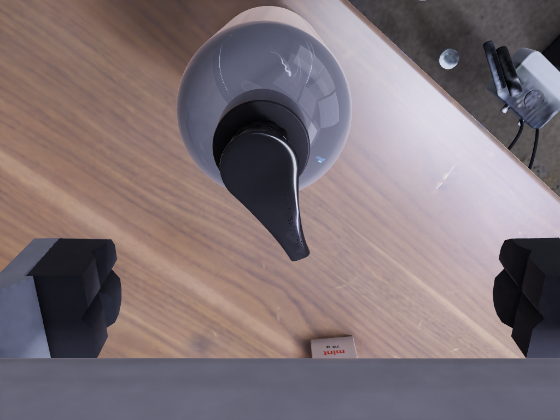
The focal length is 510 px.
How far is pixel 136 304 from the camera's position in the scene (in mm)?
391

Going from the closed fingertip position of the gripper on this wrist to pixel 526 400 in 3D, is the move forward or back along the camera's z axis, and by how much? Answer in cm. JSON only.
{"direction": "back", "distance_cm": 6.0}

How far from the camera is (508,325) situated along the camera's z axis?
0.336 ft

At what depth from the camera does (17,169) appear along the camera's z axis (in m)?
0.346

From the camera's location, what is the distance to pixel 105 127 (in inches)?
13.18

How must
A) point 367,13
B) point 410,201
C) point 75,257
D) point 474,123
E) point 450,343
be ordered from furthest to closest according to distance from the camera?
point 367,13, point 450,343, point 410,201, point 474,123, point 75,257

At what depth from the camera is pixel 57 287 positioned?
0.087 metres

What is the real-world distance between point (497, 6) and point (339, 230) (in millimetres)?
984

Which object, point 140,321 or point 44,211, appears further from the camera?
point 140,321

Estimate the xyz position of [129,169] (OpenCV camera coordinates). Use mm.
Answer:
(-102, -28, 347)

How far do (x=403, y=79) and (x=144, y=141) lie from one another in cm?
17.3

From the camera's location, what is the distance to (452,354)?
413 millimetres

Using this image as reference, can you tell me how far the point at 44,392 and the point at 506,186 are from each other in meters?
0.356

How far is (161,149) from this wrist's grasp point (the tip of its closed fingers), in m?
0.254

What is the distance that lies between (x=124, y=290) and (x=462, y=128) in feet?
0.879

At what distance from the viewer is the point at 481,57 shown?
1.164 m

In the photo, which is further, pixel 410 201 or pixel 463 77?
pixel 463 77

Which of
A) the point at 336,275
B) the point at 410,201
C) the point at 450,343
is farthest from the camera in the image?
the point at 450,343

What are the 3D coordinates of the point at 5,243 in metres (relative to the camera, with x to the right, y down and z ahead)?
(-0.198, 0.024, 0.369)

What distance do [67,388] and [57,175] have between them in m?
0.330

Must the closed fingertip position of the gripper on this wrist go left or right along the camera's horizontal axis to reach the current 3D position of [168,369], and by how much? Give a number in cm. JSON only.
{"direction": "left", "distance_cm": 1.7}

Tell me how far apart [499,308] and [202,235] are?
28.2 centimetres

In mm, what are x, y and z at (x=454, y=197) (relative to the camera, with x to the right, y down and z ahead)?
(122, -9, 357)

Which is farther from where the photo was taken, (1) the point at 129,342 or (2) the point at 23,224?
(1) the point at 129,342

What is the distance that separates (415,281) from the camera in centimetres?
38.5

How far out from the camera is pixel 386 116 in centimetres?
33.3

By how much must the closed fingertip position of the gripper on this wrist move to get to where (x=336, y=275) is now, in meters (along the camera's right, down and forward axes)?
(0.037, 0.037, 0.275)
